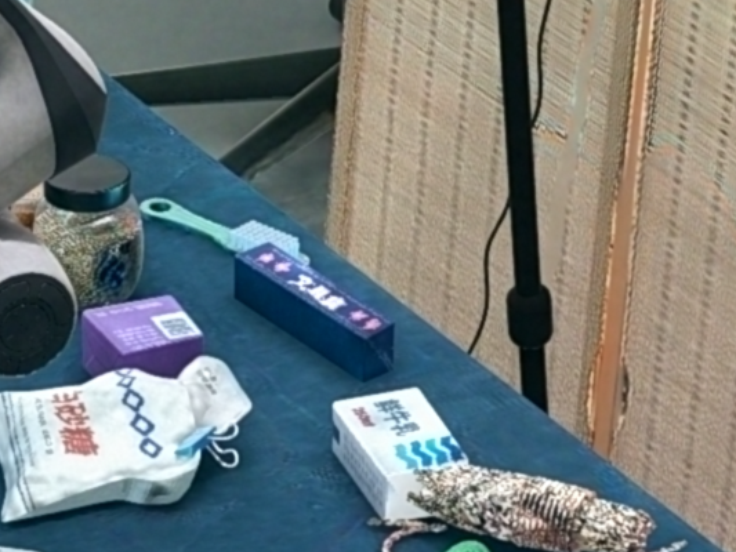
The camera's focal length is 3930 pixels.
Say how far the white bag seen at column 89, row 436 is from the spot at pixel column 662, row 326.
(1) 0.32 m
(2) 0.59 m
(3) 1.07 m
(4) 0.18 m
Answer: 3
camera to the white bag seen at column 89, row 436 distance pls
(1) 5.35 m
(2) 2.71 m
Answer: 2
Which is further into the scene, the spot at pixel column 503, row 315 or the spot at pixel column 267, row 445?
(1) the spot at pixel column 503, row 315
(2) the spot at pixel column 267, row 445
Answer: 1
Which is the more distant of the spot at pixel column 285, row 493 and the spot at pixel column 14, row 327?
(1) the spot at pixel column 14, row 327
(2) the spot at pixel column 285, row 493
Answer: 2
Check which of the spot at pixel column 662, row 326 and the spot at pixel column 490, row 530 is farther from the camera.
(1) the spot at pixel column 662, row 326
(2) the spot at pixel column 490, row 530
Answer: 1
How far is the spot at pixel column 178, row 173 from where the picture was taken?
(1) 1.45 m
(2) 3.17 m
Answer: 2
